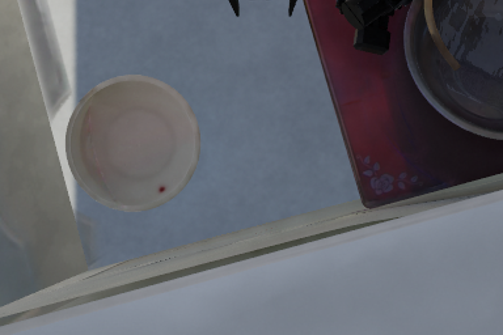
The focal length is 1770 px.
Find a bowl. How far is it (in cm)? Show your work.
Pixel: (156, 144)
Edges: (132, 74), (132, 211)
Apparent span = 211 - 74 = 137 px
Real span ~ 32.9 cm
Distance = focal length * real span / apparent span = 1770 * 32.9 / 137 = 425.1 cm
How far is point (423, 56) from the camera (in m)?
3.32
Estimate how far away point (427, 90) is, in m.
3.20
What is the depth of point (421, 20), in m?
3.30
